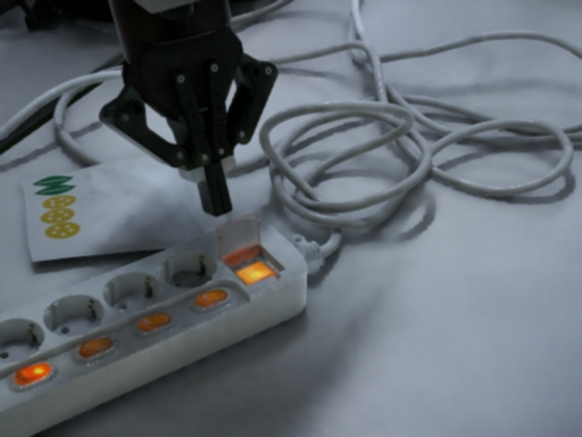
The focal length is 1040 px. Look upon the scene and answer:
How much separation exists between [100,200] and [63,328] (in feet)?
0.512

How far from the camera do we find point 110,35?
104.3 centimetres

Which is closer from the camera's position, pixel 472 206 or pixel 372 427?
pixel 372 427

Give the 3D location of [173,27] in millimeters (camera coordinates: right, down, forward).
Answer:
(-73, -118, 644)

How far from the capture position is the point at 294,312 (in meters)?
0.716

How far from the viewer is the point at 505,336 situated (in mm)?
714

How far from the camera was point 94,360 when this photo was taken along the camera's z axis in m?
0.637

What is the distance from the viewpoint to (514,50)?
1.041 m

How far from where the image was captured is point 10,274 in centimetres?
75.1

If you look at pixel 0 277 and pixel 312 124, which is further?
pixel 312 124

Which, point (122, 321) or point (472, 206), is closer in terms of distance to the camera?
point (122, 321)

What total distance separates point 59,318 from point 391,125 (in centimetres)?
32.1

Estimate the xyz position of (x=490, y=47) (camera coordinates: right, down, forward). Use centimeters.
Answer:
(20.1, -17.2, 104.5)

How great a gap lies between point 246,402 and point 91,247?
0.183 m

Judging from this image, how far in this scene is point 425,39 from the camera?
105.5 centimetres

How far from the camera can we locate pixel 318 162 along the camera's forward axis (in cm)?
87.5

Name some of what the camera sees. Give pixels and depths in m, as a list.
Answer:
- white power strip (84, 363): 0.634 m
- white power cable (372, 106): 0.770 m
